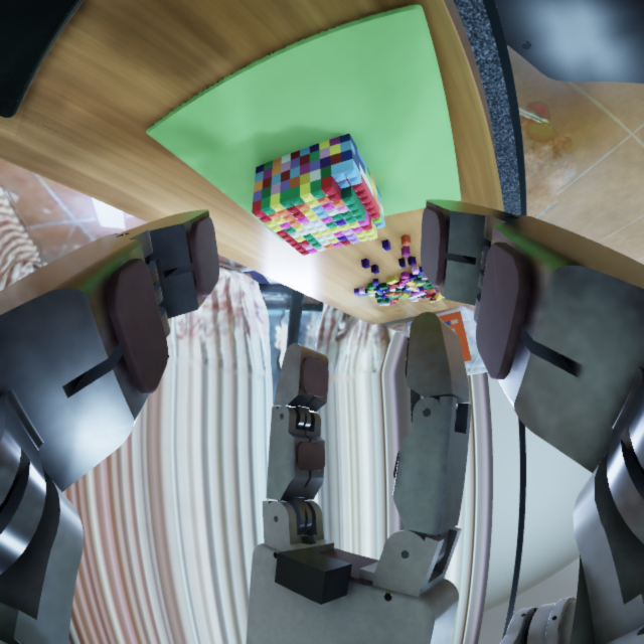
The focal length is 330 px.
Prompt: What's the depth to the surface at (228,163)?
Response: 23.1 centimetres

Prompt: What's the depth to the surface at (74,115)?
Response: 15.3 centimetres

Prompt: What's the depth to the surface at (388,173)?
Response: 25.1 centimetres

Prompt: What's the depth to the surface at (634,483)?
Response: 2.4 centimetres

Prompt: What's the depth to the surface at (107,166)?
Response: 21.3 centimetres

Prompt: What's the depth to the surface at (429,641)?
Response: 10.5 centimetres

